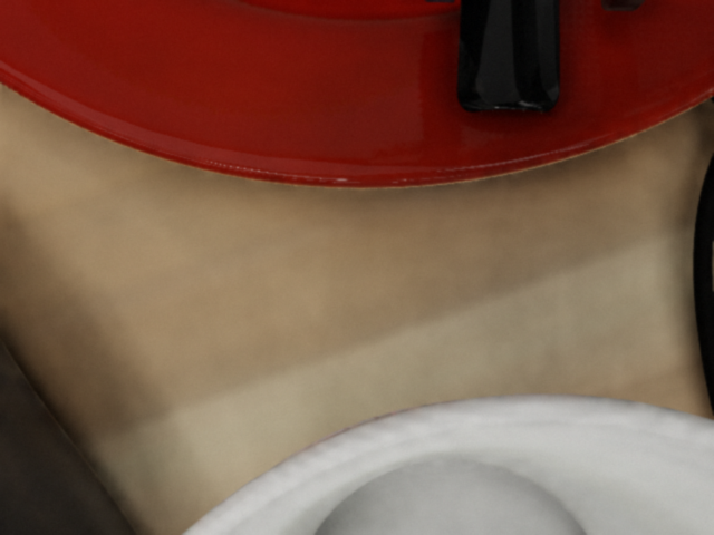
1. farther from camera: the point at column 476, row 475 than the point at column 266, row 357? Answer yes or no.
no
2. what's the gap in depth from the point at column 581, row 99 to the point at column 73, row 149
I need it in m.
approximately 0.028m
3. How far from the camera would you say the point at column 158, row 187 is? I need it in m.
approximately 0.177m
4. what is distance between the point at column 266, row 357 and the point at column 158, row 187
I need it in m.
approximately 0.045m
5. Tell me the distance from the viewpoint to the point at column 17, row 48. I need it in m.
approximately 0.157m
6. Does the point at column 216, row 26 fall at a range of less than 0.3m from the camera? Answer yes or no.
yes
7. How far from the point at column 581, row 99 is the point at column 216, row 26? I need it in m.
approximately 0.075m
